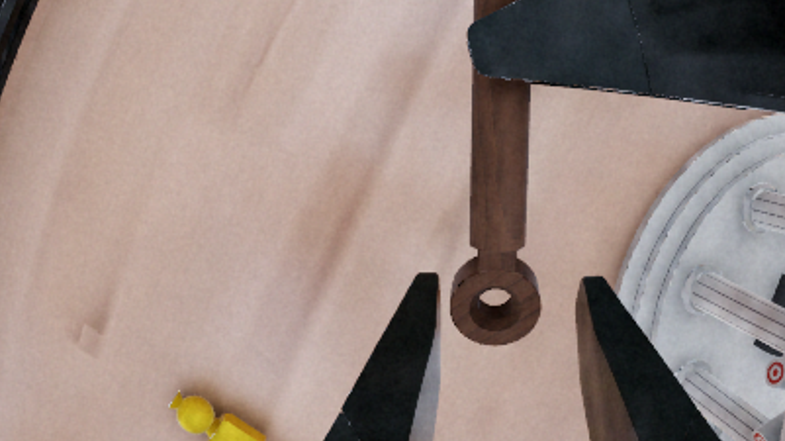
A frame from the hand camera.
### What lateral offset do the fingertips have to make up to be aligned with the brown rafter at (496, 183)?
0.002 m left

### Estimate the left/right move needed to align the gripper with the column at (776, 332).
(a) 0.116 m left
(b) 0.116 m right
(b)

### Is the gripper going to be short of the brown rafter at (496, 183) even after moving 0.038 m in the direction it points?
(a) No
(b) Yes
(a)

